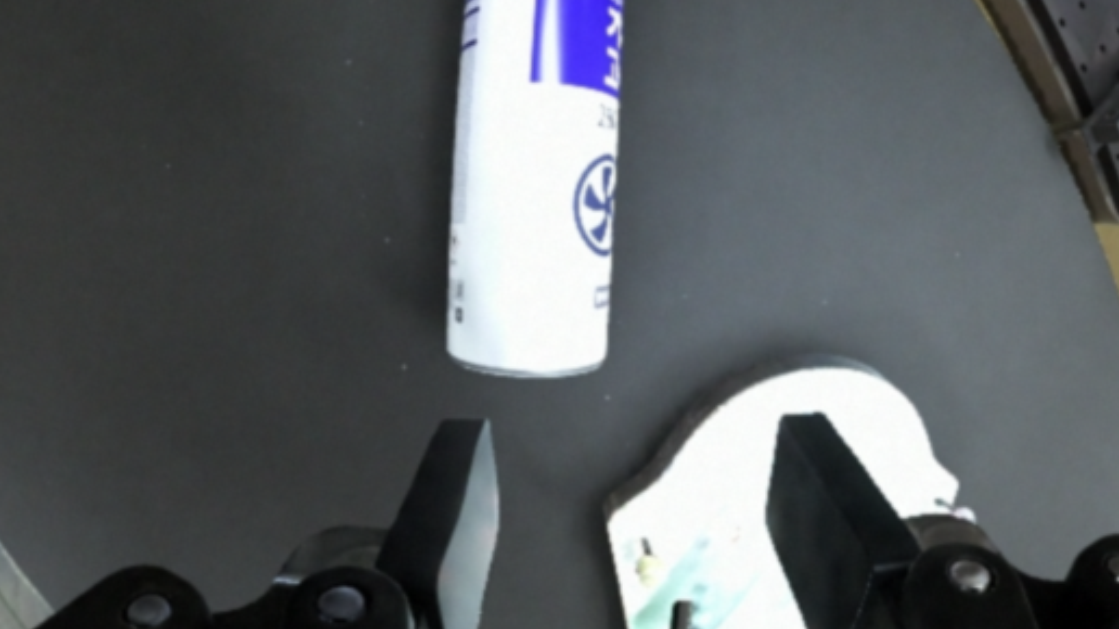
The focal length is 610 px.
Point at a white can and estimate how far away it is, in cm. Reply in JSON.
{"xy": [523, 20], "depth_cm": 18.9}
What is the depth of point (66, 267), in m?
0.237
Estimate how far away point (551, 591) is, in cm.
27.3
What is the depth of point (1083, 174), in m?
0.288
